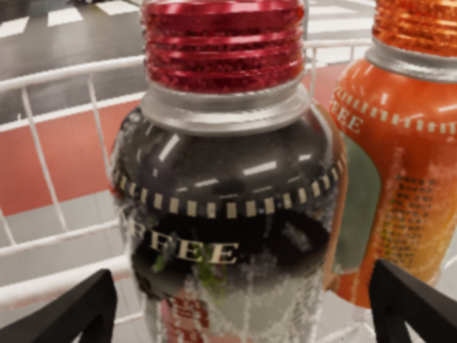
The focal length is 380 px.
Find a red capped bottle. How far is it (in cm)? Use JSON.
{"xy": [231, 286], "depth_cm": 8.2}
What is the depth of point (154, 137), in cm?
8.2
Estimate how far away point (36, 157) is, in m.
1.60
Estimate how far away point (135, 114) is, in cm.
9.3
